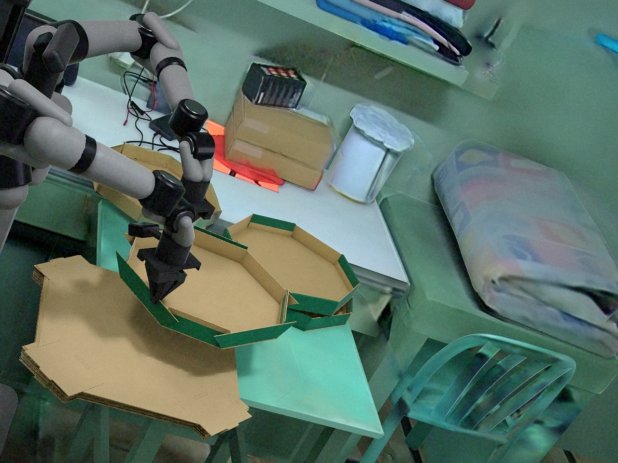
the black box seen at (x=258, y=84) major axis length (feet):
0.6
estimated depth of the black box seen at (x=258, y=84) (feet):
9.3
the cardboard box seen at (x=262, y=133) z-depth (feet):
9.2
